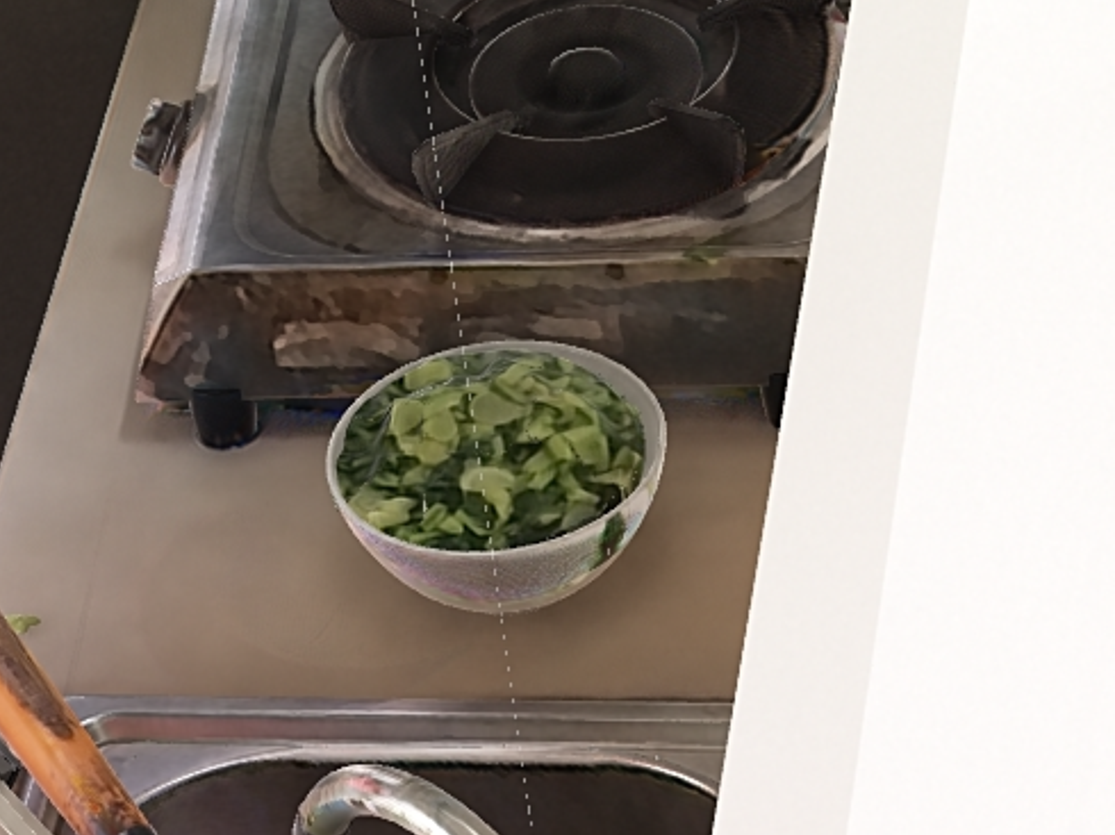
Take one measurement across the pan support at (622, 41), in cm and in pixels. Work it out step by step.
Actual size ≈ 23.7 cm
Edges: (341, 66), (832, 23)
Size in pixels = √((832 - 341)² + (66 - 23)²) = 493 px
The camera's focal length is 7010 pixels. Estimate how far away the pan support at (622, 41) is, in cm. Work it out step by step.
Depth = focal length × actual size / size in pixels = 7010 × 23.7 / 493 = 337.0 cm
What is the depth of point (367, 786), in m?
2.67
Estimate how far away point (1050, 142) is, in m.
2.64
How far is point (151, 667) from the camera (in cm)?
326.4
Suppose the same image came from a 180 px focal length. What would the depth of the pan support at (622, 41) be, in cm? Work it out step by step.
Depth = focal length × actual size / size in pixels = 180 × 23.7 / 493 = 8.7 cm
